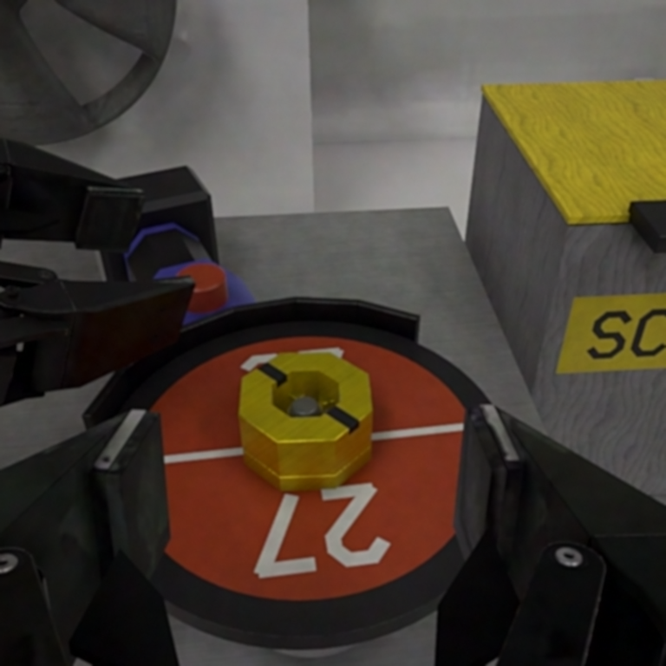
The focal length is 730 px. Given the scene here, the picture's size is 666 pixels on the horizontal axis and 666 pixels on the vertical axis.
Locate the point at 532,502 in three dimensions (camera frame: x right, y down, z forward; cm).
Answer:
(3.1, 2.7, 11.5)

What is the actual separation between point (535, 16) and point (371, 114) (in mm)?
267

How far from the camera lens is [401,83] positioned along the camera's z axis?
1065 millimetres

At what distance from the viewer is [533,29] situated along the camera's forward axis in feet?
3.431

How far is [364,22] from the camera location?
102.2 cm

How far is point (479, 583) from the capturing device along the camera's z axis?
0.341 ft

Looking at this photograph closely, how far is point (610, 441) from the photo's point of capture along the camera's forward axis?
0.474m

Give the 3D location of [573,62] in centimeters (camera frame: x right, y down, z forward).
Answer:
(35.4, -39.8, 107.4)

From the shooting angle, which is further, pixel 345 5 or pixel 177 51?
pixel 345 5

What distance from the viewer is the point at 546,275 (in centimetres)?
40.6

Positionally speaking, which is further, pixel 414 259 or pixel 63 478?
pixel 414 259

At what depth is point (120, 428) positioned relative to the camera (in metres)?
0.127

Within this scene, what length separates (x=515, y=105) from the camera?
0.486m

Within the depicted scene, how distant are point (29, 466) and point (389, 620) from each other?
0.402 ft

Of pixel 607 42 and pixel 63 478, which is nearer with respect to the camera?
pixel 63 478

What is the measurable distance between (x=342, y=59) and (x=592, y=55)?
1.206 feet

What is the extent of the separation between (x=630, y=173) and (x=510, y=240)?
8.7 cm
